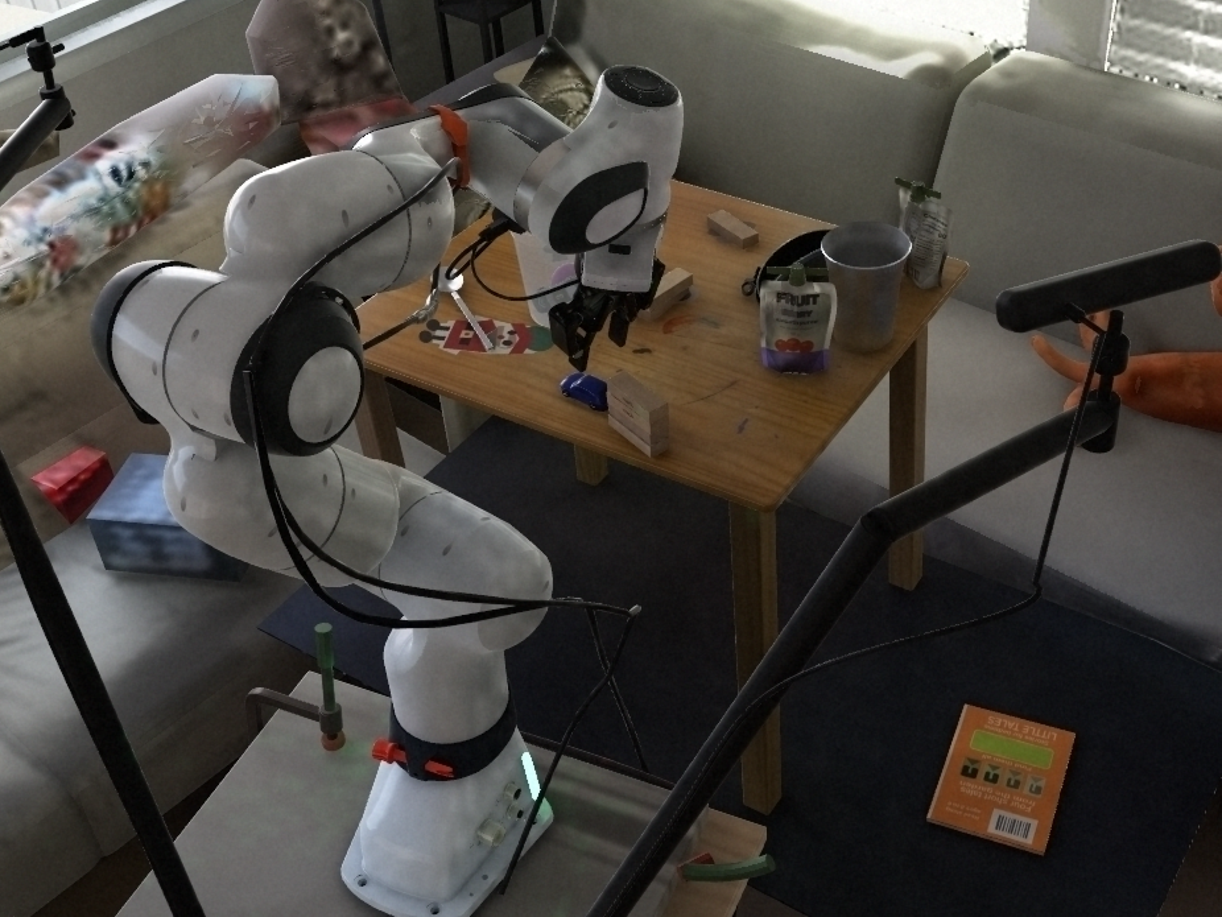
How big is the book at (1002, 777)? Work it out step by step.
Actual size: about 13.8 cm
Opposite edges: (944, 761), (1059, 794)
Apparent size = sqrt((1059 - 944)^2 + (794 - 761)^2) = 120 px
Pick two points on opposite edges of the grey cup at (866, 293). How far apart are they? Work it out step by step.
Actual size: about 14.2 cm
Opposite edges: (866, 221), (866, 350)
Apparent size = 350 - 221 = 129 px
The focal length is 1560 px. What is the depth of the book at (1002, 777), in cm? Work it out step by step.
Depth = focal length * actual size / apparent size = 1560 * 13.8 / 120 = 179.4 cm
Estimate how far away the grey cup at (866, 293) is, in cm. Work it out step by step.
Depth = focal length * actual size / apparent size = 1560 * 14.2 / 129 = 171.7 cm
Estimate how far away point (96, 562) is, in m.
2.477
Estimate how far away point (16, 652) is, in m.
2.336
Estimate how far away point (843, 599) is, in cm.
104.9
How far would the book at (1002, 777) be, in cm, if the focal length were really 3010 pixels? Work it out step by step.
Depth = focal length * actual size / apparent size = 3010 * 13.8 / 120 = 346.1 cm
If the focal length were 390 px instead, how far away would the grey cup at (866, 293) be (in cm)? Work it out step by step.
Depth = focal length * actual size / apparent size = 390 * 14.2 / 129 = 42.9 cm
